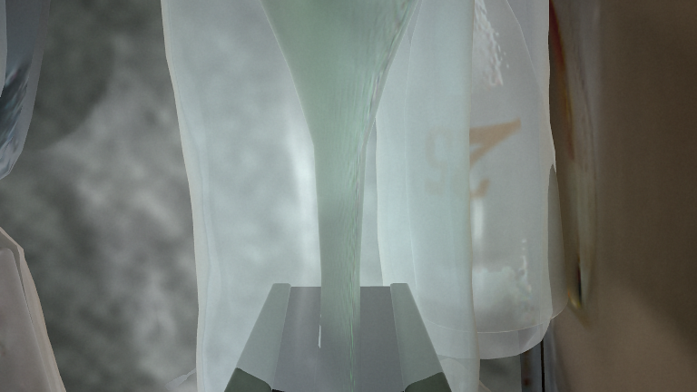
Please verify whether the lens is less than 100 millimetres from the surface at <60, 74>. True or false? false
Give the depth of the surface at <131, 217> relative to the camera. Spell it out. two hundred forty-four millimetres
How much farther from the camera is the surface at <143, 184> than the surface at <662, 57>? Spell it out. ninety-seven millimetres
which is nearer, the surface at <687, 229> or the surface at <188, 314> the surface at <687, 229>
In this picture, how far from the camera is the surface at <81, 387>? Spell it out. two hundred fifty-seven millimetres
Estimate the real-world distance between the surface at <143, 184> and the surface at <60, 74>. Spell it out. forty-eight millimetres
